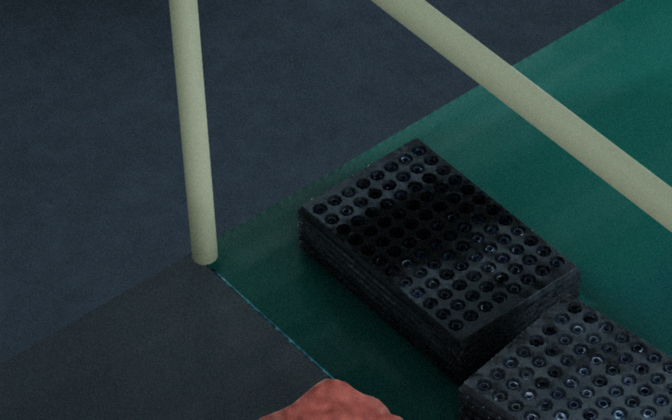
Measured from the camera, the farther of the point at <447, 152> and the point at <325, 167> is the point at <325, 167>.
Of the pair the point at <602, 39> and the point at <147, 226>, the one farther out is the point at <147, 226>.
The point at <642, 285> appears at a camera distance of 286 cm.
By my estimate, the point at <272, 254> is 290 cm from the camera.
The depth at the point at <644, 314> is 283 cm.
The distance separating the point at <602, 39> and the point at <644, 314> is roughly 44 cm.
